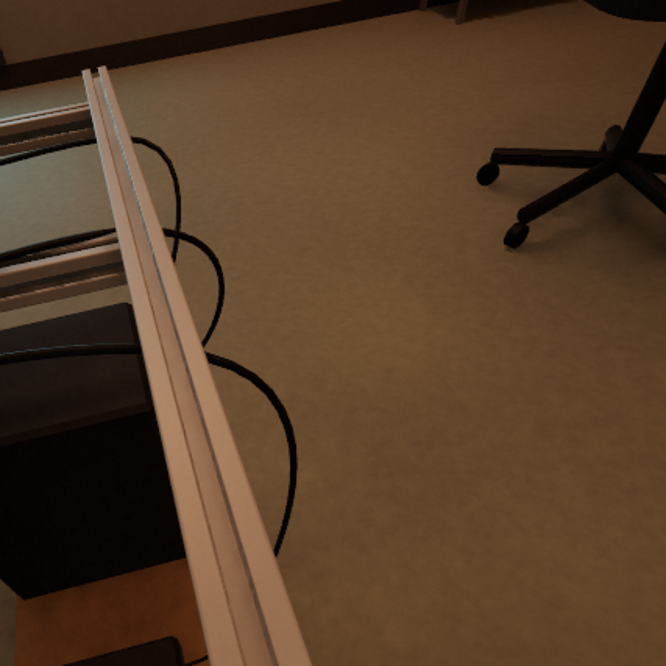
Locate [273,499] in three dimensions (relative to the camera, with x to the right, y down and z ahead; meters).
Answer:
(-0.108, 0.299, 0.779)

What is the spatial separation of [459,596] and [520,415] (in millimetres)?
408

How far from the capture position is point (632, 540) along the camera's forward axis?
0.786 metres

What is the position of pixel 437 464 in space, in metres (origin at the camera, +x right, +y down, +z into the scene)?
(0.171, 0.254, 0.878)

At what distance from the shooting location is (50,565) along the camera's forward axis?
411 mm

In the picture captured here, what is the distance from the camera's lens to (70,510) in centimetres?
38.1

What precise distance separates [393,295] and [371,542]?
2.271 ft

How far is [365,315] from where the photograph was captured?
4.035ft

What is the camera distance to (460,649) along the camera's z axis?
1.996 ft

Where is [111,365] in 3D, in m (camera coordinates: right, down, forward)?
(-0.196, 0.033, 0.393)

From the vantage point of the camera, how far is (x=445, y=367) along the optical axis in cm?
109.3

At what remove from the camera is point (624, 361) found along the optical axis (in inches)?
44.75

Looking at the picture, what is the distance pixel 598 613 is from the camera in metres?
0.679

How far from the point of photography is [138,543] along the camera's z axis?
44.7 centimetres
